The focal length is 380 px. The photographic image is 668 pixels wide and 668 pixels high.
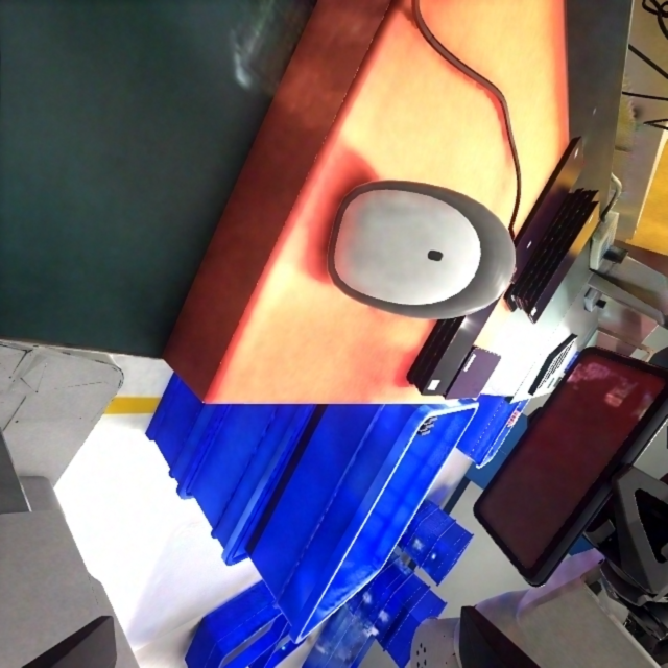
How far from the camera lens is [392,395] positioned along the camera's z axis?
1.335 feet

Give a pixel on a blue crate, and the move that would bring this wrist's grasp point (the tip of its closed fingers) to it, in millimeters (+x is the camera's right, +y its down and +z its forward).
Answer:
(306, 550), offset (-50, 409, 756)

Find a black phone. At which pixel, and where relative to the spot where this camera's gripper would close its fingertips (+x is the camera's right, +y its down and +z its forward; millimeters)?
[470,323], offset (154, -88, 299)

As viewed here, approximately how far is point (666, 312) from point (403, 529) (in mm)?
1053

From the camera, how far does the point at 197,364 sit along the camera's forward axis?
221 millimetres

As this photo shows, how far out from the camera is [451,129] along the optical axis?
25.5cm

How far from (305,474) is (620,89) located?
37.65 inches

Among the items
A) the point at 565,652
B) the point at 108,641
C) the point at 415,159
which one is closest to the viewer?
the point at 108,641

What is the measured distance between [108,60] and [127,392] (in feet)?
3.74

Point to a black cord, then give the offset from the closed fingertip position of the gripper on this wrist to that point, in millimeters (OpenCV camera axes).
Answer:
[416,15], offset (51, -225, 79)

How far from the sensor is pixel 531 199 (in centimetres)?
42.8

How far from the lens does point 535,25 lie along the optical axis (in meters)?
0.27

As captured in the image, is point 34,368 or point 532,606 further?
point 34,368

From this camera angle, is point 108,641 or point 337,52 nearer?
point 108,641

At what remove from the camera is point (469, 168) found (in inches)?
11.64

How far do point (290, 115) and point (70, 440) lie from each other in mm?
866

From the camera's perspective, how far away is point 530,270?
511 mm

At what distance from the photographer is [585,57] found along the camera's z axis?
484mm

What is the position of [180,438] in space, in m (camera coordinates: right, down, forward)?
(-0.465, 0.317, 1.149)

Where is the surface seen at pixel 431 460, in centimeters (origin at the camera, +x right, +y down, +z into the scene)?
(28.3, 36.7, 110.2)
